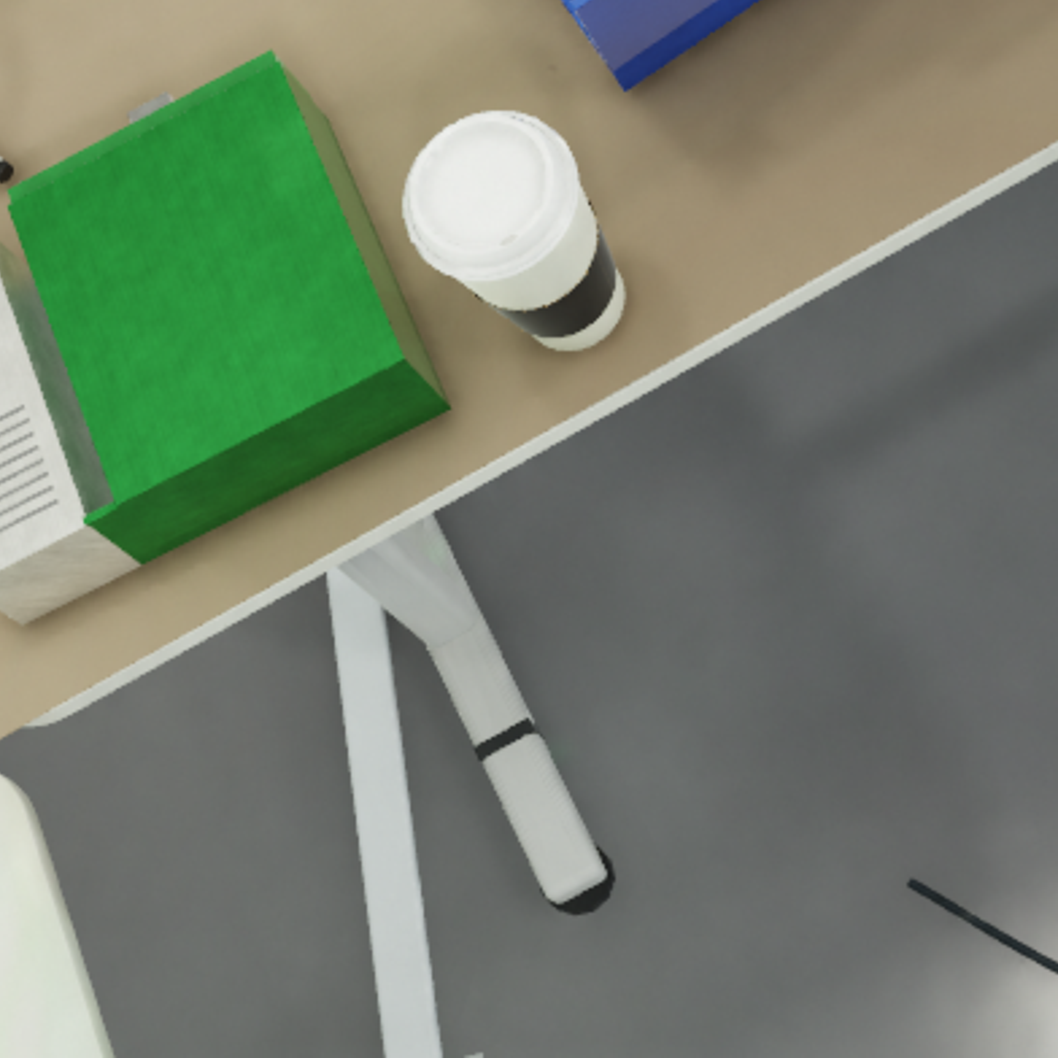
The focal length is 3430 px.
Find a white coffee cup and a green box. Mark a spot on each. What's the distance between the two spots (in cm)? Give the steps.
White coffee cup: at (576, 298), depth ≈ 183.8 cm
Green box: at (82, 381), depth ≈ 192.5 cm
Difference in the image plane ≈ 27.2 cm
Depth difference = 192.5 - 183.8 = 8.7 cm
Straight-line distance = √(difference in the image plane² + depth difference²) = √(27.2² + 8.7²) = 28.6 cm
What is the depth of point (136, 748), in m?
2.923
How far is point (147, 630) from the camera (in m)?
1.948
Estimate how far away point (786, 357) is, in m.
2.831
